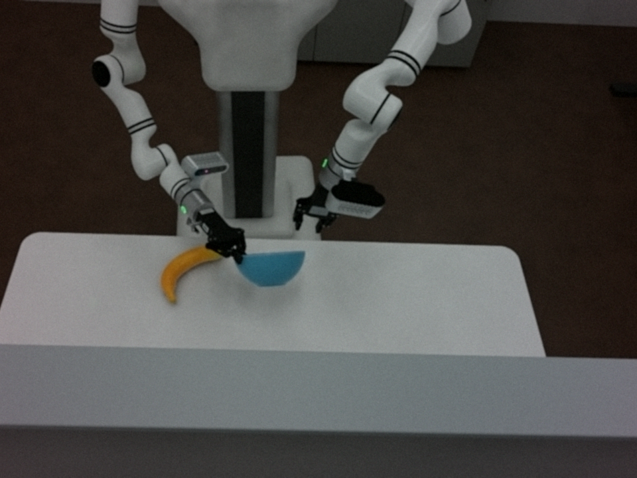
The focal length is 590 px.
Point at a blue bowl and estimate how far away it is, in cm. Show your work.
Location: (255, 270)
Edges: (238, 271), (301, 267)
Size in the image = √((301 - 238)² + (271 - 267)²) = 63 px
Actual size ≈ 12.4 cm
Distance = focal length × actual size / size in the image = 590 × 12.4 / 63 = 116.1 cm
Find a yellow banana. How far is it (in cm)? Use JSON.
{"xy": [186, 256], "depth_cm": 135.8}
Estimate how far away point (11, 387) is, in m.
0.51
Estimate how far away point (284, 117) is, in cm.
279.1
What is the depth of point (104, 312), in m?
1.31
